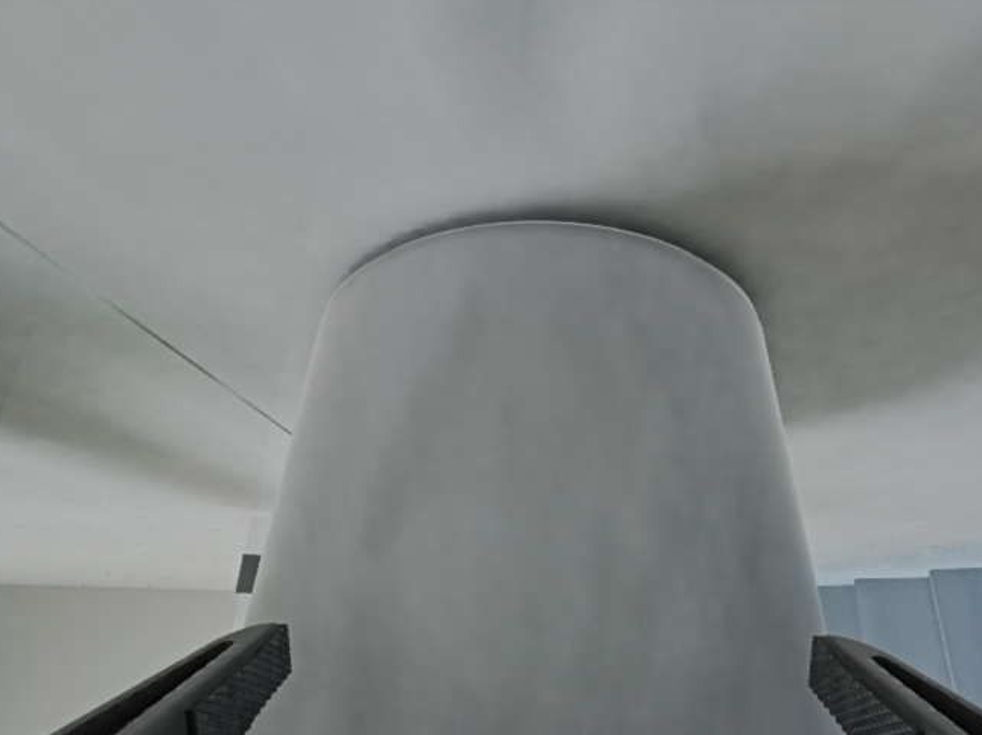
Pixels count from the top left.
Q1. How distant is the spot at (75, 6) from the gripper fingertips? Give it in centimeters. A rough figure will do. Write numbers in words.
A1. sixteen centimetres

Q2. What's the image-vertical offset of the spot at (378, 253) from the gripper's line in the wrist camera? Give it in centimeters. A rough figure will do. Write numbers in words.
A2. eight centimetres up

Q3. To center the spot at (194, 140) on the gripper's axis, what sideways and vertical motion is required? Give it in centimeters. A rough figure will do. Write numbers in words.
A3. nine centimetres to the left, then eleven centimetres up

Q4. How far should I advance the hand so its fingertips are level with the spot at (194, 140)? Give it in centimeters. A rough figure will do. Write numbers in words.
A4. five centimetres

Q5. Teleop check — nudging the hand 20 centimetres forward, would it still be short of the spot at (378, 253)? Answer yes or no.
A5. no

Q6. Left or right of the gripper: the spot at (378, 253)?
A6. left

